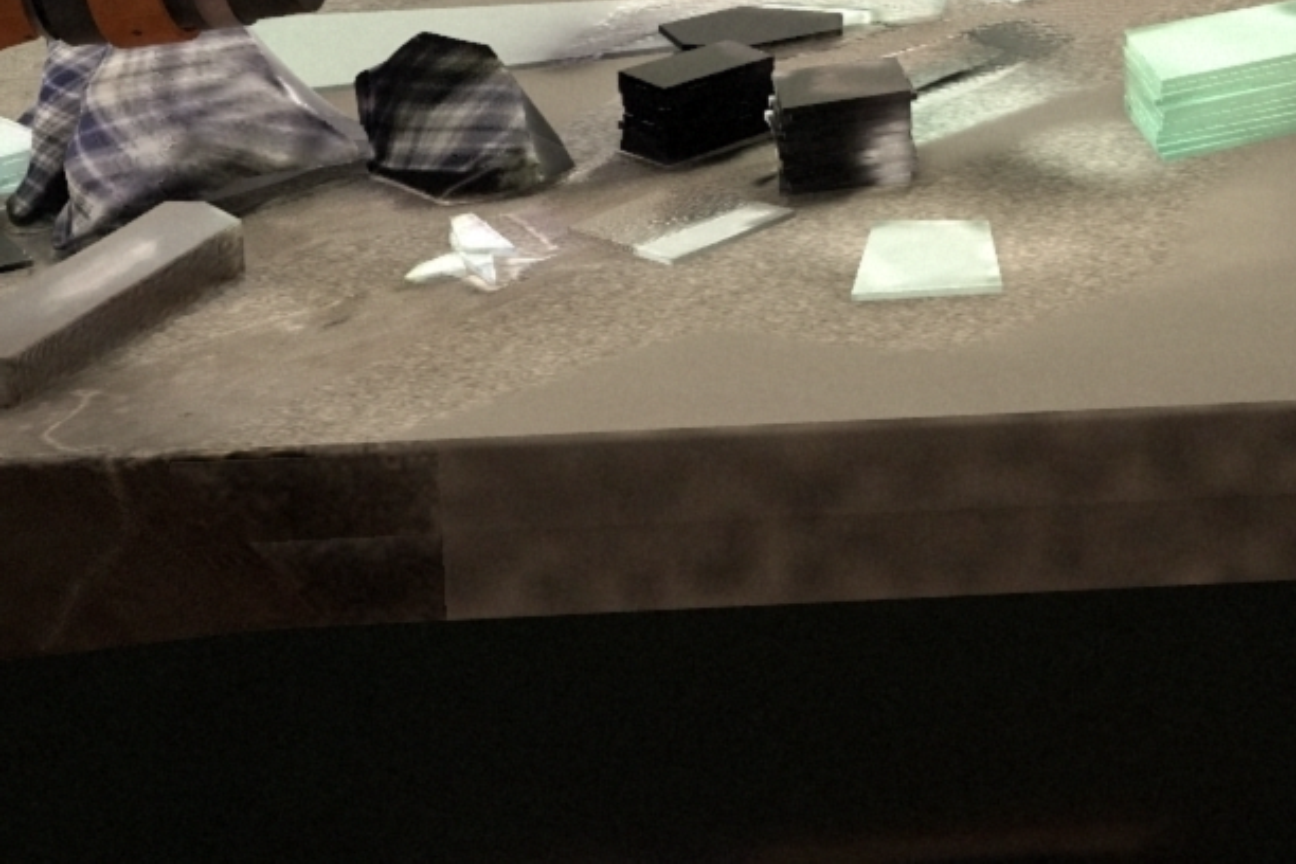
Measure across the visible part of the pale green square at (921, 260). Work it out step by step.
True size ≈ 6.5 cm
Opposite edges: (862, 260), (997, 260)
Size in pixels = 997 - 862 = 135 px
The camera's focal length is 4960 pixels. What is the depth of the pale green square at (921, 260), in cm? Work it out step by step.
Distance from the camera = focal length · true size / size in pixels = 4960 · 6.5 / 135 = 238.8 cm
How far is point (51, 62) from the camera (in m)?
2.50
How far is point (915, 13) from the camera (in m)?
2.71
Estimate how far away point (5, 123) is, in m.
2.52
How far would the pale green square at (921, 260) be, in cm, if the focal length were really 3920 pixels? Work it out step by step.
Distance from the camera = focal length · true size / size in pixels = 3920 · 6.5 / 135 = 188.7 cm
